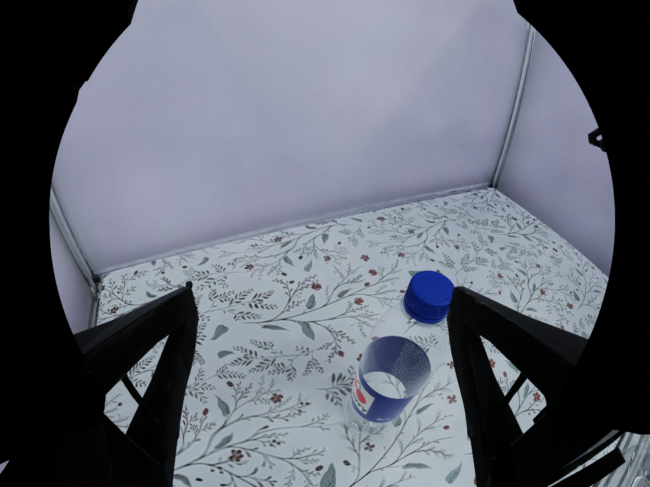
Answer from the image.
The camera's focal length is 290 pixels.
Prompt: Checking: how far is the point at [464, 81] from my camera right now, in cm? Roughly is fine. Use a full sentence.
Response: The point at [464, 81] appears at a camera distance of 60 cm.

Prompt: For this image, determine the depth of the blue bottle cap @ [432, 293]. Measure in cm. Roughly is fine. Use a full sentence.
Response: Looking through the camera, the blue bottle cap @ [432, 293] is about 16 cm away.

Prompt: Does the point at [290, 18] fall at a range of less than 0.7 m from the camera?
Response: Yes

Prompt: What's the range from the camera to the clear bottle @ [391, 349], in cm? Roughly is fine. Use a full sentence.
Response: Looking through the camera, the clear bottle @ [391, 349] is about 18 cm away.

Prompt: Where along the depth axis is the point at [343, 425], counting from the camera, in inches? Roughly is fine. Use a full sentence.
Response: The point at [343, 425] has a depth from the camera of 12 in.

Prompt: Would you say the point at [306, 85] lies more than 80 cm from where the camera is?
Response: No

